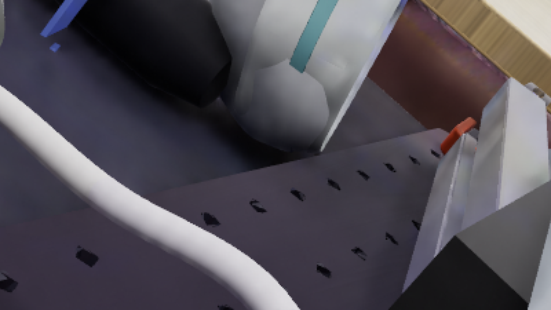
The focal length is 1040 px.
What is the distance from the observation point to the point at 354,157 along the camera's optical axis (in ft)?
1.18

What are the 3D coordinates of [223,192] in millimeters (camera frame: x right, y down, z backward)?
(-14, 10, -279)

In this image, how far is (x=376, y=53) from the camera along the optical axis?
1.276 feet

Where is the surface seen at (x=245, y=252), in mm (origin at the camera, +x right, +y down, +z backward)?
(-7, 24, -259)

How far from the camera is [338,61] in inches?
12.18

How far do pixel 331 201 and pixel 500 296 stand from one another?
148 millimetres

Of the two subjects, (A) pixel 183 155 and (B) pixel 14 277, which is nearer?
(B) pixel 14 277

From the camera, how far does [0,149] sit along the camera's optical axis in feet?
0.86

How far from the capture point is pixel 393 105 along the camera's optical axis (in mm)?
500

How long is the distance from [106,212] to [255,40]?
0.18 metres

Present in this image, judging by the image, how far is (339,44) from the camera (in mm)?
308

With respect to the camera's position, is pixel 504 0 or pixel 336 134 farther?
pixel 504 0

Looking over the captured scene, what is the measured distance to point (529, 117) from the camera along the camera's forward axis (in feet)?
1.17

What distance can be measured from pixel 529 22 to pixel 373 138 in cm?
15.8

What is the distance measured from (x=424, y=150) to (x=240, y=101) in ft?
0.36

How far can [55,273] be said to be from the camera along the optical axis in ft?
0.68

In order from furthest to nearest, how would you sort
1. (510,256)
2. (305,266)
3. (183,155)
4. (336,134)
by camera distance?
(336,134)
(183,155)
(305,266)
(510,256)
